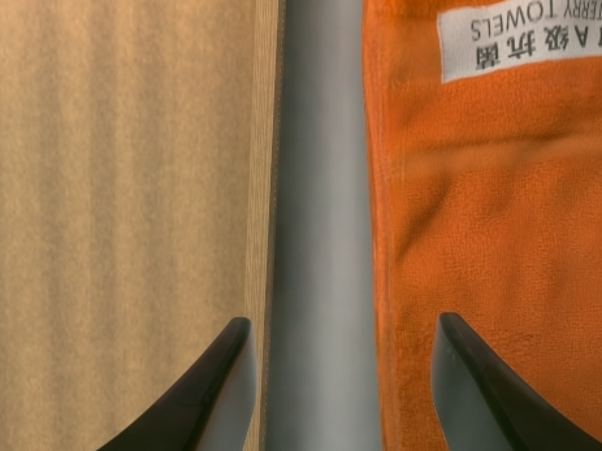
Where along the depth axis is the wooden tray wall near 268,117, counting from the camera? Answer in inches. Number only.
6.6
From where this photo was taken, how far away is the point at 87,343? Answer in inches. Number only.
7.7
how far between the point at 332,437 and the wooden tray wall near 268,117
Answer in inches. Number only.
5.7
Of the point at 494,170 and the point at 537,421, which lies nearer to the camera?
point at 537,421
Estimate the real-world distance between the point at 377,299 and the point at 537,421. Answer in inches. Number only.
4.3
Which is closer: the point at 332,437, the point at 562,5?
point at 562,5
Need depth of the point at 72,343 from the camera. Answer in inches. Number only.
7.7
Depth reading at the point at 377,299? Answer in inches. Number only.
7.1
